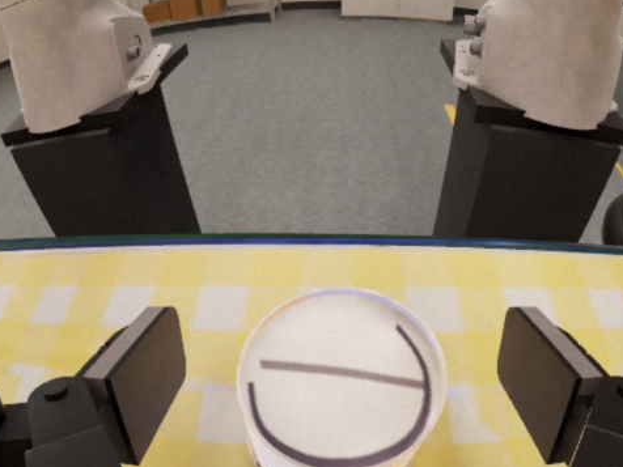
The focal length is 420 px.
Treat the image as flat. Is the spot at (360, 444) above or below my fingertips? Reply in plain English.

The spot at (360, 444) appears below the fingertips in the image.

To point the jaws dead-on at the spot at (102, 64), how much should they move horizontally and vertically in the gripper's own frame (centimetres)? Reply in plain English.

Needs 23.2 cm left and 13.8 cm up to point at the spot at (102, 64).

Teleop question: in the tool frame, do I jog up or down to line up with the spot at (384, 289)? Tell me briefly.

It's down in the gripper's frame.

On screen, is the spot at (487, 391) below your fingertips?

Yes.

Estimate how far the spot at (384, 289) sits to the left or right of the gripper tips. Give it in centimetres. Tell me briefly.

It's 2.2 cm right.

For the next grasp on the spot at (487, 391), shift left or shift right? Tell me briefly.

Right!

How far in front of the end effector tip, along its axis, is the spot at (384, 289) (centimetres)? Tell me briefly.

About 9.9 cm, forward only.

